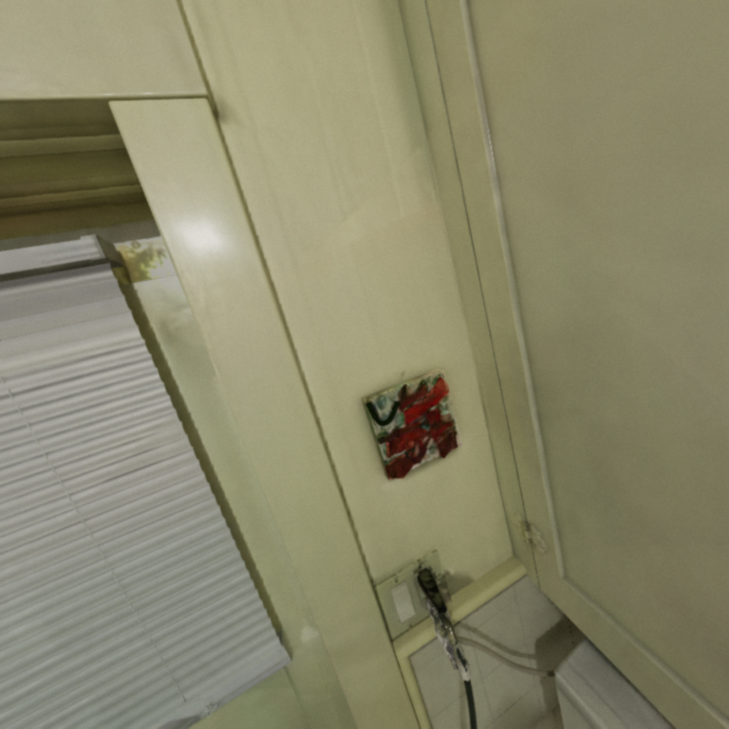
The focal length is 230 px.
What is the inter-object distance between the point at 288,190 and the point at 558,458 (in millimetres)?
488

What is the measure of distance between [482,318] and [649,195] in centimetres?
18.4

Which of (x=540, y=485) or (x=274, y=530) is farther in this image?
(x=274, y=530)

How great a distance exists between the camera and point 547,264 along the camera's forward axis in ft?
0.798

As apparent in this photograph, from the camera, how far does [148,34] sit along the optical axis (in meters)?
0.229

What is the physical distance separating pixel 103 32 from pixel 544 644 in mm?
1082

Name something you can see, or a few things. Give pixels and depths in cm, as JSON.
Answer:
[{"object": "wall socket", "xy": [402, 592], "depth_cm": 37.4}]

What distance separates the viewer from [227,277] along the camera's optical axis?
0.870 ft

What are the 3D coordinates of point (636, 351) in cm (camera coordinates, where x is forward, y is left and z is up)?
(19.8, -23.3, 1.1)

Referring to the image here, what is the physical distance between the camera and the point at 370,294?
331 millimetres

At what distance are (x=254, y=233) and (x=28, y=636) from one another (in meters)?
0.624

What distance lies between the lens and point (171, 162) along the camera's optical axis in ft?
0.797

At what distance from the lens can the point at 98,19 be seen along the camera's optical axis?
21.8 centimetres

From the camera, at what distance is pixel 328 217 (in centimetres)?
30.7

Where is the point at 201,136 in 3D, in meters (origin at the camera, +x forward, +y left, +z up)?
(0.248, 0.174, 0.245)

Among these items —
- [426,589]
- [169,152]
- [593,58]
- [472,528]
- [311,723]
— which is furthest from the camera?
[311,723]

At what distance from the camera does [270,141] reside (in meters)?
0.281

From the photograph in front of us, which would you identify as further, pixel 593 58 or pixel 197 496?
pixel 197 496
